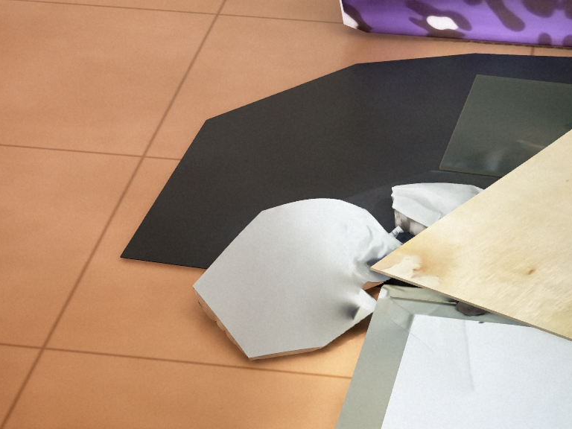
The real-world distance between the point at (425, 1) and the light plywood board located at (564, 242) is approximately 1.9 ft.
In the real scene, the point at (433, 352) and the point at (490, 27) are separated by 2.6 ft, point to point.
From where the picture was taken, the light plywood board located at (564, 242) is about 7.2 ft away.
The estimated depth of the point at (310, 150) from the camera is 8.0 ft.
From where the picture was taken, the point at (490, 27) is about 8.8 ft away.
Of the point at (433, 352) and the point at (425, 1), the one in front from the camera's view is the point at (433, 352).
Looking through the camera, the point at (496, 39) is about 8.8 ft away.
